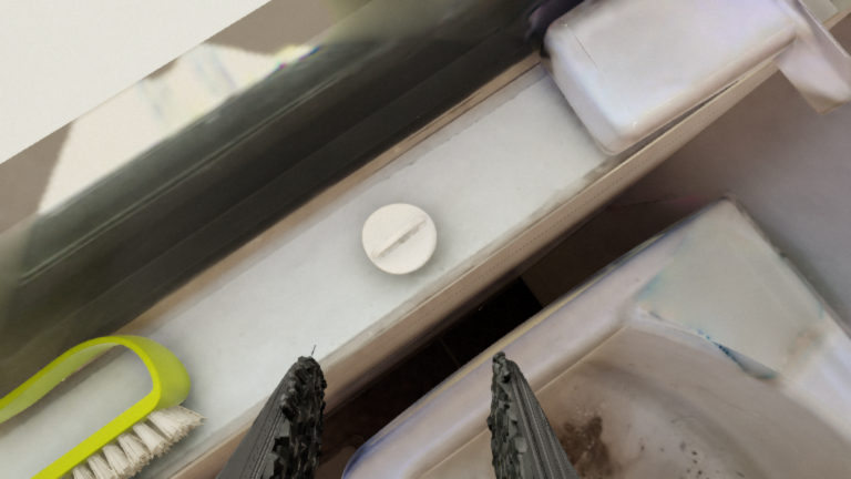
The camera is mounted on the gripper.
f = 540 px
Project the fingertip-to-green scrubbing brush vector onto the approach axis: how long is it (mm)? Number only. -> 15
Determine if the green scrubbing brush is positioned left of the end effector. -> Yes
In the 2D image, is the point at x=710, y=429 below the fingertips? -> Yes
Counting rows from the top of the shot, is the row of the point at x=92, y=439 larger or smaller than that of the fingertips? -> Larger
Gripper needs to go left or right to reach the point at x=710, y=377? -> right
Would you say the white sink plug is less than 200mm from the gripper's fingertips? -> Yes
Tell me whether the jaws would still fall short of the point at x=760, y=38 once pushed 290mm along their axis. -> No
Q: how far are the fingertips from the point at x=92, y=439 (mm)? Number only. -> 119
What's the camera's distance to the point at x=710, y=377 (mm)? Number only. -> 474
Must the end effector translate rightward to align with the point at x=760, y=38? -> Yes
